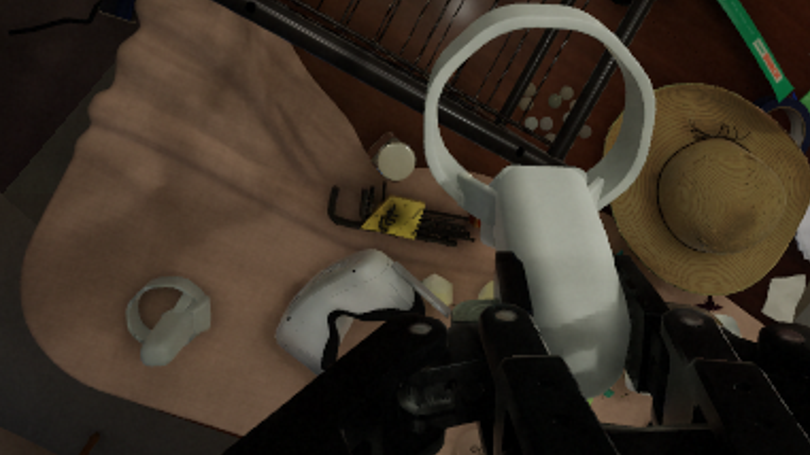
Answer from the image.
the black metal rack at x=343, y=54 left/right of gripper: Left.
Cam-frame end effector up/down to face the black metal rack at x=343, y=54: Up.
the black metal rack at x=343, y=54 depth along approach from the gripper tips: 15 centimeters.
